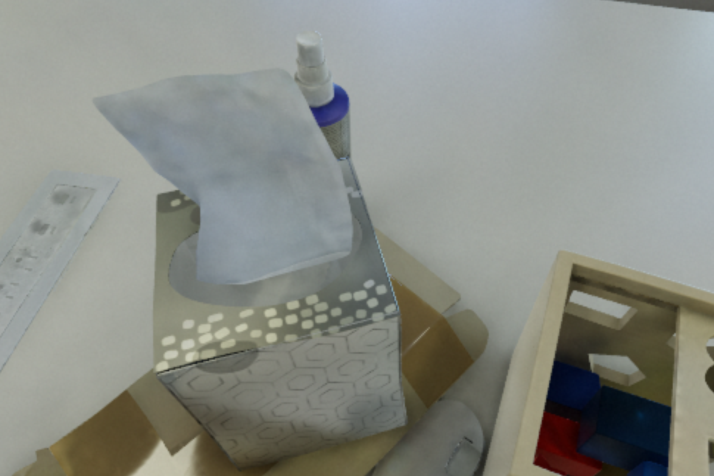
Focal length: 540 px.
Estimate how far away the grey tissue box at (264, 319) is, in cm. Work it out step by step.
Physical size: about 10.9 cm
Edges: (153, 341), (394, 294)
Apparent size = sqrt((394 - 153)^2 + (341 - 294)^2) = 246 px
Distance from the camera = focal length * physical size / apparent size = 540 * 10.9 / 246 = 23.9 cm
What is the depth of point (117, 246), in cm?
49.0
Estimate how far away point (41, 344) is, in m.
0.43
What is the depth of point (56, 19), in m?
0.70
